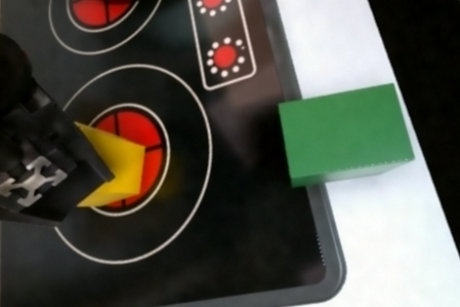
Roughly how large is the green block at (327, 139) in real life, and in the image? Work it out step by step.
Real size ≈ 3.8 cm
Endpoints: (284, 147), (405, 125)
Apparent size = √((405 − 284)² + (147 − 125)²) = 123 px
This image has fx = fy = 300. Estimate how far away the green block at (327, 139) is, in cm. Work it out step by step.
Distance = focal length × real size / apparent size = 300 × 3.8 / 123 = 9.3 cm
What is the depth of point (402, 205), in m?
0.121
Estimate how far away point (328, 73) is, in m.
0.140
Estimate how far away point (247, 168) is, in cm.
13.8
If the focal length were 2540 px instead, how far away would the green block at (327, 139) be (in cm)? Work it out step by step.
Distance = focal length × real size / apparent size = 2540 × 3.8 / 123 = 78.5 cm
